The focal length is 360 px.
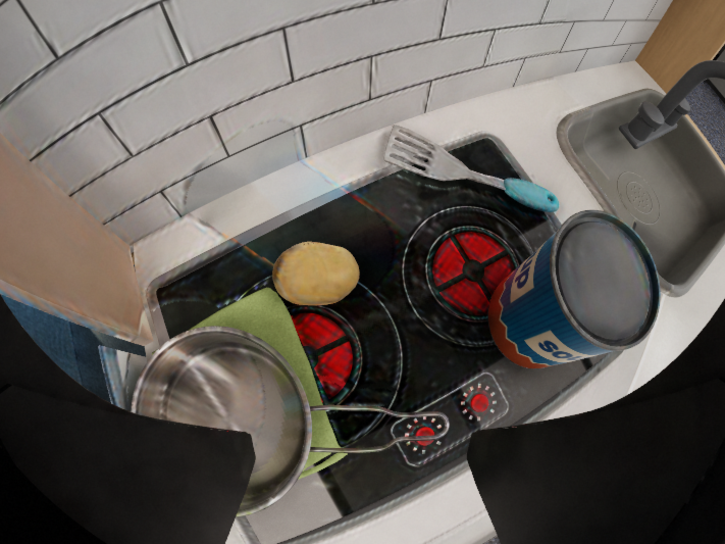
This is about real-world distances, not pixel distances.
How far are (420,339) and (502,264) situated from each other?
0.239 ft

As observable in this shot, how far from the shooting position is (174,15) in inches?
4.44

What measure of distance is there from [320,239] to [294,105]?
0.279ft

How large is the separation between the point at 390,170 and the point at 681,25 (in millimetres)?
410

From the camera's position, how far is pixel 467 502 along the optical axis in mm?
177

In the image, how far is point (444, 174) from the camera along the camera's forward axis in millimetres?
239

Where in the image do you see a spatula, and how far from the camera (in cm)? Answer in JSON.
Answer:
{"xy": [516, 190], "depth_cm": 22.7}

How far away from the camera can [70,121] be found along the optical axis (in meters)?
0.12

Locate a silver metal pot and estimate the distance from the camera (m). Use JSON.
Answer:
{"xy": [220, 389], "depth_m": 0.191}

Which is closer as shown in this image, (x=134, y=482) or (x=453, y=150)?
(x=134, y=482)

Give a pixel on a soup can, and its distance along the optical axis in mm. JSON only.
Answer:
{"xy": [527, 313], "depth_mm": 157}

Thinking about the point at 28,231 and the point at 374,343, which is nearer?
the point at 28,231

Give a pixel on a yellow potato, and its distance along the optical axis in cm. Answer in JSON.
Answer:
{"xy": [334, 275], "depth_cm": 19.1}

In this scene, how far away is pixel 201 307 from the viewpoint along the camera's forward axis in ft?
0.69

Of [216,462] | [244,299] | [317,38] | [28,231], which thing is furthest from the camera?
[244,299]

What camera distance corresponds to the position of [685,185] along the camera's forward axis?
1.043ft

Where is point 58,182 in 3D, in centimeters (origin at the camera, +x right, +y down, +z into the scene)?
(-16.7, -5.0, 14.6)

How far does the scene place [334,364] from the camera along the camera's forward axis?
0.660ft

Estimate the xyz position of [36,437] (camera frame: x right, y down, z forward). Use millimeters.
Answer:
(-36, 18, 26)

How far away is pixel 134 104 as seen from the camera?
0.14 meters

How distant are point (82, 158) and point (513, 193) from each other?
26.3cm
